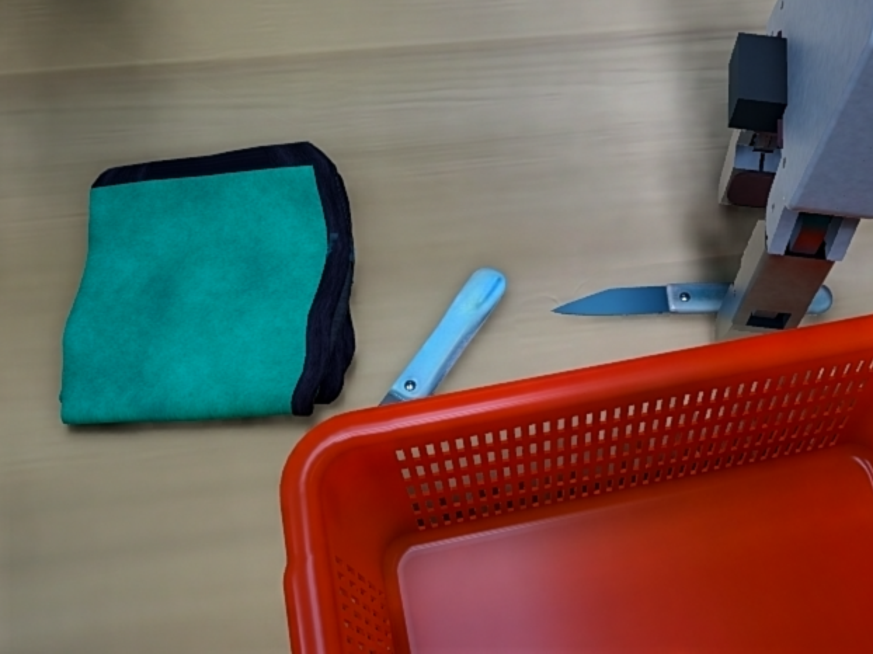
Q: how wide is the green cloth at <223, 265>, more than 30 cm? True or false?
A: False
